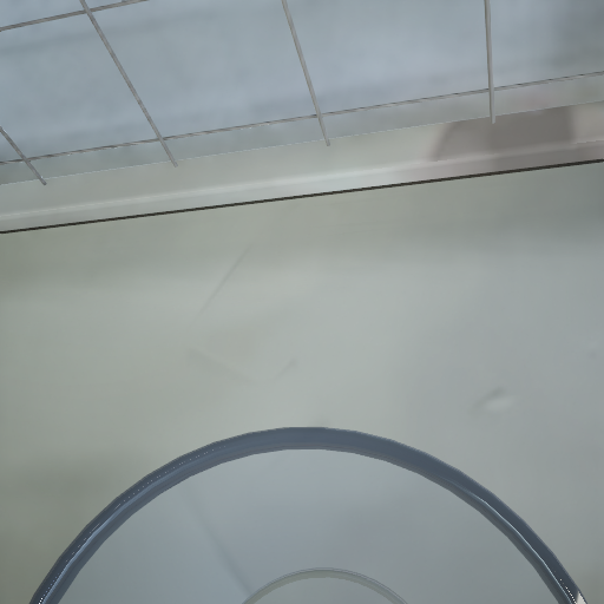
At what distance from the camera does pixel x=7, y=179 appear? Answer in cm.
Approximately 38.5 cm

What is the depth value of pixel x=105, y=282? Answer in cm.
Approximately 29.4 cm

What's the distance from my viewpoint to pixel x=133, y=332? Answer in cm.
Approximately 27.5 cm

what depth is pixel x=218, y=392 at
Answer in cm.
Approximately 24.9 cm

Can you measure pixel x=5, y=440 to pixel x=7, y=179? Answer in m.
Approximately 0.180 m

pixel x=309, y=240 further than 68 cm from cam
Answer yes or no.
No

